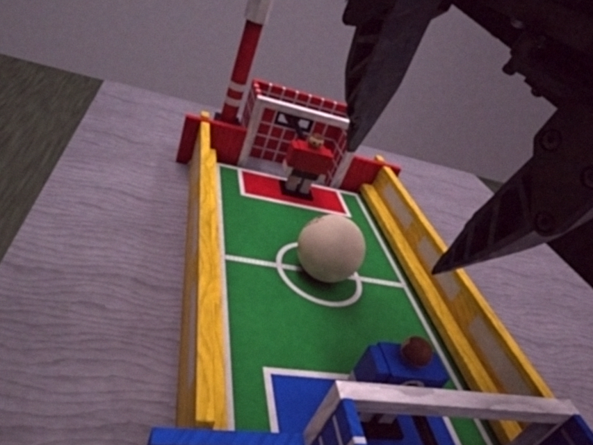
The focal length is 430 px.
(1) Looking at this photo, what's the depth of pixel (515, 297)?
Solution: approximately 34.9 cm
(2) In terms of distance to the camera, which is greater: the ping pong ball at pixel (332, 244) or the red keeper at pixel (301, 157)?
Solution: the red keeper
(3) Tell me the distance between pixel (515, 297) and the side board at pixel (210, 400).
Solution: approximately 28.8 cm
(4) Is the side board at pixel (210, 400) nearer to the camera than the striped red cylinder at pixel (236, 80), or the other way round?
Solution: the side board
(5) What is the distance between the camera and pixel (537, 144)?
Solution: approximately 12.4 cm
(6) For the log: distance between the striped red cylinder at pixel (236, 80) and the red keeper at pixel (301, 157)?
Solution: approximately 7.5 cm
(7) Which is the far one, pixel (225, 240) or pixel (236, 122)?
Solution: pixel (236, 122)
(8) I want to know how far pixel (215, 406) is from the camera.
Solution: approximately 16.2 cm
